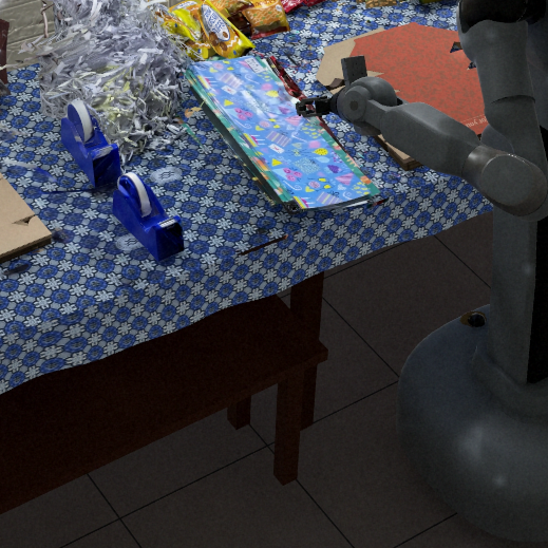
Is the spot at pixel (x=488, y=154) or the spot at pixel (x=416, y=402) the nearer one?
spot at pixel (x=488, y=154)
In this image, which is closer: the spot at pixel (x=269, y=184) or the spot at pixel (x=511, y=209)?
spot at pixel (x=511, y=209)
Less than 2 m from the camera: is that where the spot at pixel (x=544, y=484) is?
no
